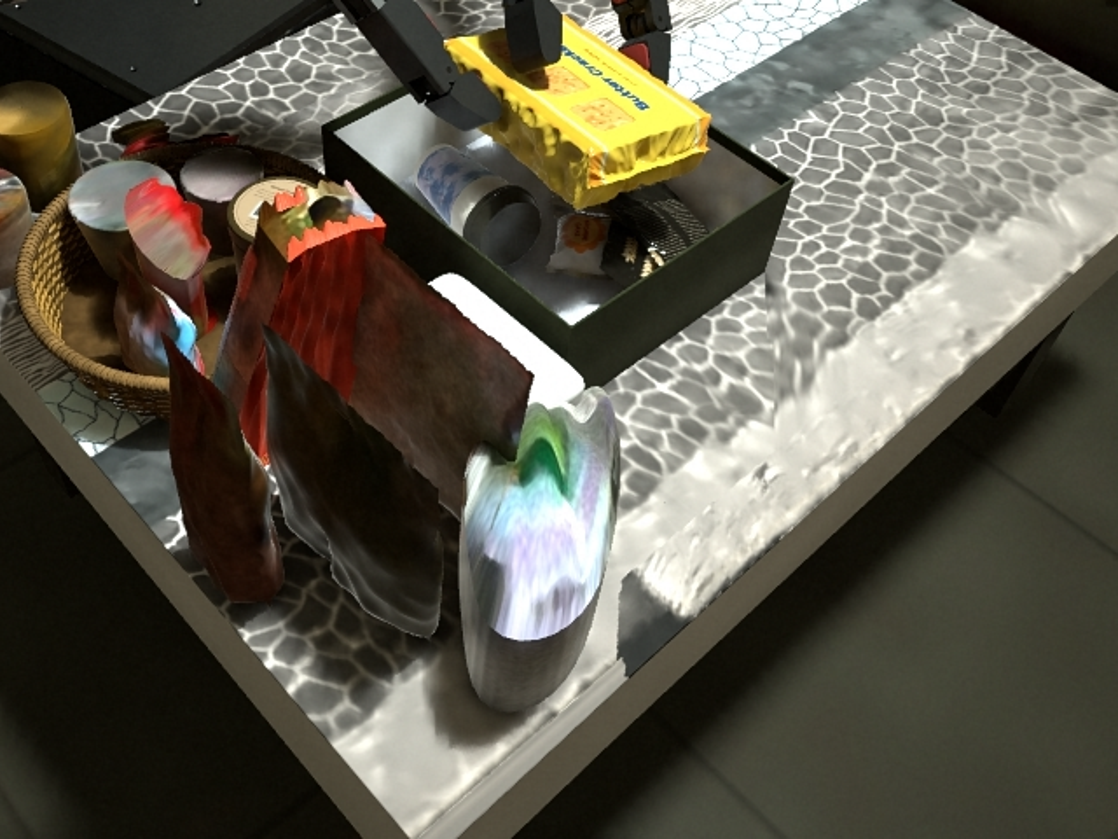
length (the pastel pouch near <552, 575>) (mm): 229
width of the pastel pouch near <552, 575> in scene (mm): 109
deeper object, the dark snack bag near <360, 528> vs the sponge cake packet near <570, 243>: sponge cake packet
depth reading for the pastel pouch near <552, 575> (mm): 828
